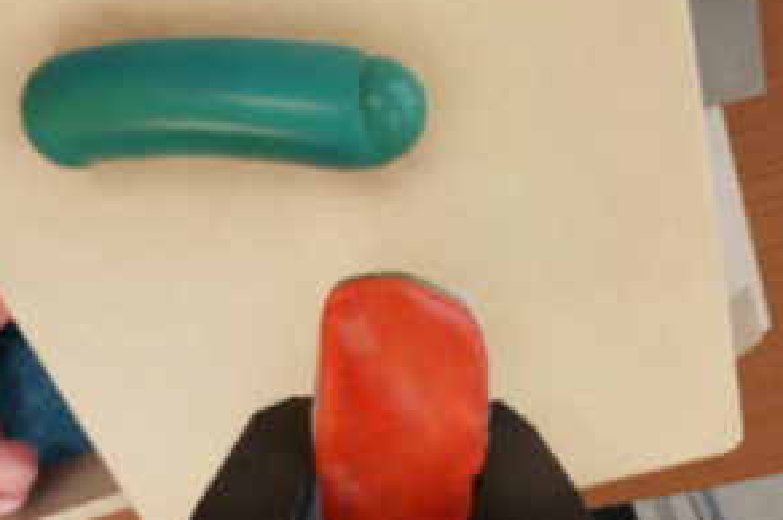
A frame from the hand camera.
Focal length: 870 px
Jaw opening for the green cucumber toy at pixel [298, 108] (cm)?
2.1 cm
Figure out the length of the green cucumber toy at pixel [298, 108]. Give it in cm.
6.9 cm
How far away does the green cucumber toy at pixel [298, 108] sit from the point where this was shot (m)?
0.143 m
